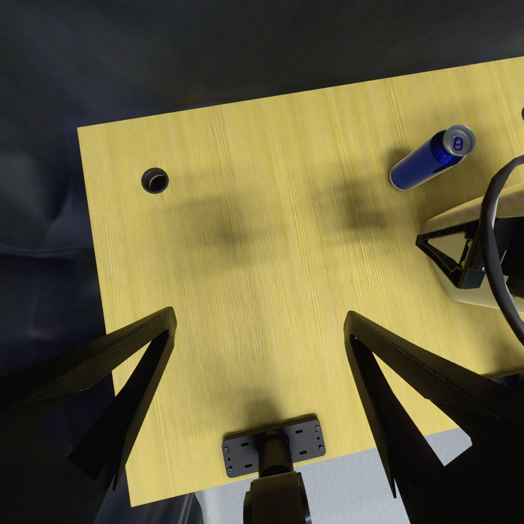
In this image, how far are the gripper's fingertips from the spot at pixel <450, 161>, in cm? Roughly is fine. Return JSON. Answer: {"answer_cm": 42}
Right or left: which way to slide the gripper toward the spot at pixel <330, 260>? Return JSON. Answer: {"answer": "right"}
how much further forward from the fingertips to the spot at pixel <521, 191>
Answer in cm. Roughly is fine. Return JSON. Answer: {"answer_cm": 19}
Give me the depth of the spot at pixel <330, 260>. Answer in cm. Roughly is fine. Return JSON. Answer: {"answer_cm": 38}
In which direction and by how much should the end effector translate sideways to align with the spot at pixel <521, 191>, in cm? Roughly is fine. Return JSON. Count right as positive. Answer: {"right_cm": 37}
